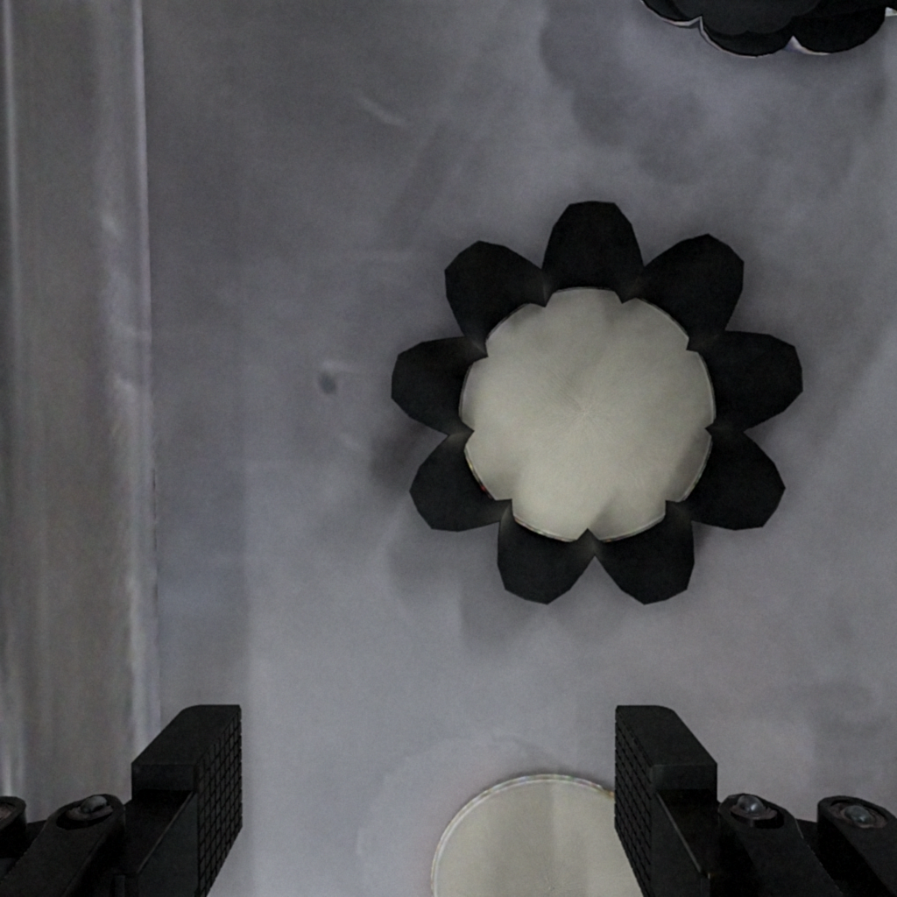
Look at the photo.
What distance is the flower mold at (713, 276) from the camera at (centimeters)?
Approximately 12.0 centimeters

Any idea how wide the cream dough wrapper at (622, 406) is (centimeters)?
Approximately 4.6 centimeters

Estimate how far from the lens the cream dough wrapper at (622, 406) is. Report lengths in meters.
Approximately 0.128 meters

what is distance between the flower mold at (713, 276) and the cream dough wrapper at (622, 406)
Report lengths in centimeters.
Approximately 2.6 centimeters

